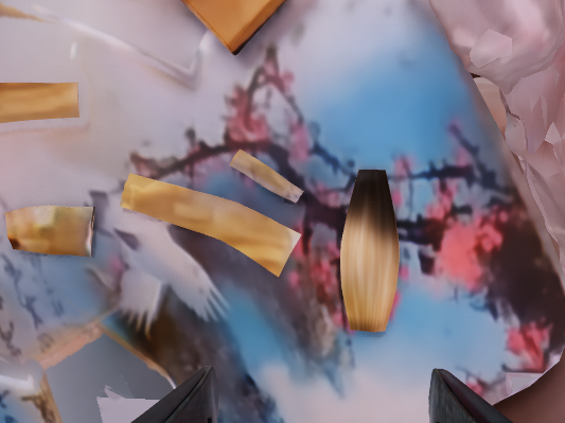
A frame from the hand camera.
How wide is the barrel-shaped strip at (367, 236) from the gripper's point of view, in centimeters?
approximately 3.3cm
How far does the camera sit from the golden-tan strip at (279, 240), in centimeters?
approximately 18.8cm
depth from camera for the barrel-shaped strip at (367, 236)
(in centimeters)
approximately 18.4cm
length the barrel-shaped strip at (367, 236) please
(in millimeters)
approximately 92mm
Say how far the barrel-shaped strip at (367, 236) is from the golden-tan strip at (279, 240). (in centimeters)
approximately 5.0cm
